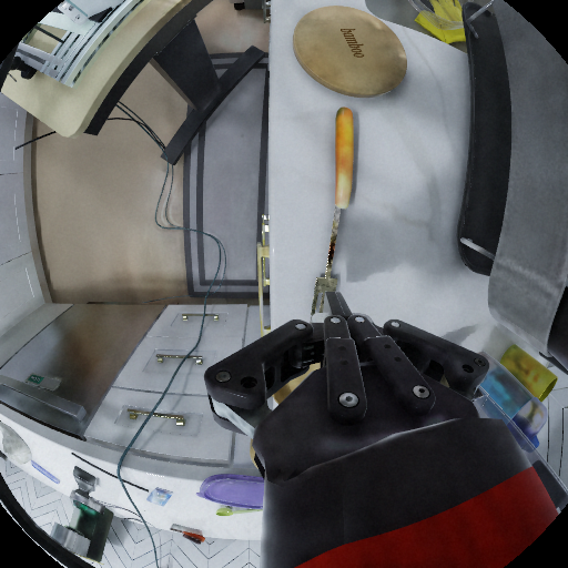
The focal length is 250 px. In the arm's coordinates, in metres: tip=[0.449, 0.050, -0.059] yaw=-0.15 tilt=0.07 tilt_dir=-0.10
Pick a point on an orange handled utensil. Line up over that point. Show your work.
Orange handled utensil: pixel (326, 283)
Going straight down, the gripper lands at: (321, 287)
Offset right in the image: about 0.004 m
Offset up in the image: about 0.004 m
Image right, in the arm's axes = (cos(yaw), sin(yaw)) = (cos(-0.15), sin(-0.15)) = (0.989, -0.149)
Image up, in the arm's axes = (-sin(yaw), cos(yaw)) = (0.149, 0.989)
Move = offset right * image right + offset up * image up = 0.004 * (0.989, -0.149) + 0.004 * (0.149, 0.989) = (0.005, 0.003) m
Target = tip + move = (0.449, 0.050) + (0.005, 0.003) = (0.454, 0.053) m
Distance to move = sqrt(0.005^2 + 0.003^2) = 0.006 m
Lined up before the move (within 0.02 m)? 0.006 < 0.02, so yes
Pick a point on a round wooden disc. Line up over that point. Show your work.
Round wooden disc: pixel (324, 40)
Going straight down, the gripper lands at: (321, 287)
Offset right in the image: about -0.002 m
Offset up in the image: about 0.203 m
Image right, in the arm's axes = (cos(yaw), sin(yaw)) = (cos(-0.15), sin(-0.15)) = (0.989, -0.149)
Image up, in the arm's axes = (-sin(yaw), cos(yaw)) = (0.149, 0.989)
Move = offset right * image right + offset up * image up = -0.002 * (0.989, -0.149) + 0.203 * (0.149, 0.989) = (0.028, 0.201) m
Target = tip + move = (0.449, 0.050) + (0.028, 0.201) = (0.477, 0.251) m
Distance to move = sqrt(0.028^2 + 0.201^2) = 0.203 m
Lined up before the move (within 0.02 m)? 0.203 >= 0.02, so no
